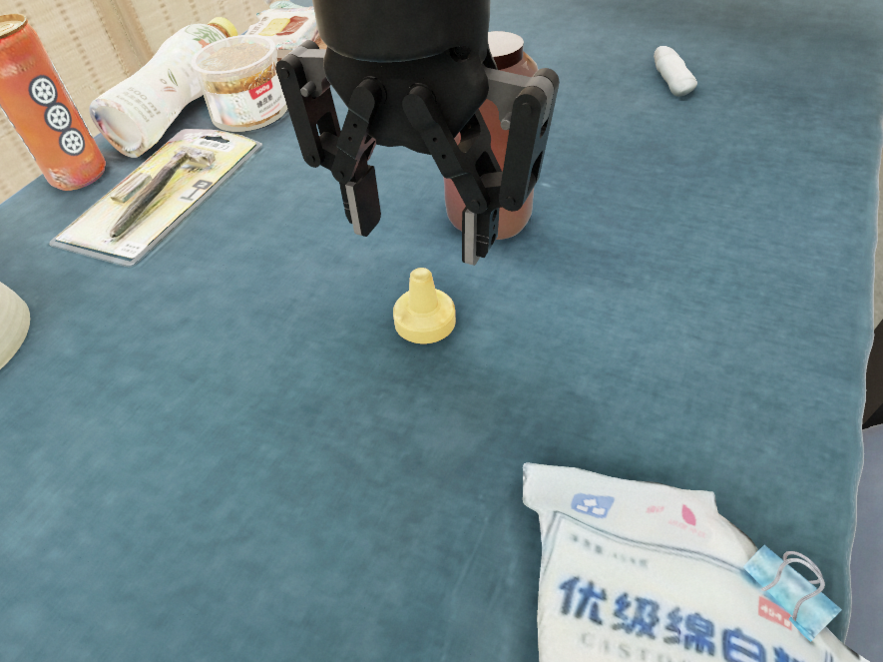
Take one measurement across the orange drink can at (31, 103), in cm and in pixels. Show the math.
Actual size ≈ 5.7 cm
Edges: (8, 118), (63, 84)
Apparent size = √((63 - 8)² + (118 - 84)²) = 65 px
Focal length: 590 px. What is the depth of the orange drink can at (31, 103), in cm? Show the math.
Depth = focal length · actual size / apparent size = 590 · 5.7 / 65 = 51.7 cm
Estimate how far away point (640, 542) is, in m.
0.260
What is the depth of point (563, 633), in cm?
23.0
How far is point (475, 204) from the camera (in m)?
0.293
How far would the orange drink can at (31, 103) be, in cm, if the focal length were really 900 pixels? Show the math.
Depth = focal length · actual size / apparent size = 900 · 5.7 / 65 = 78.9 cm
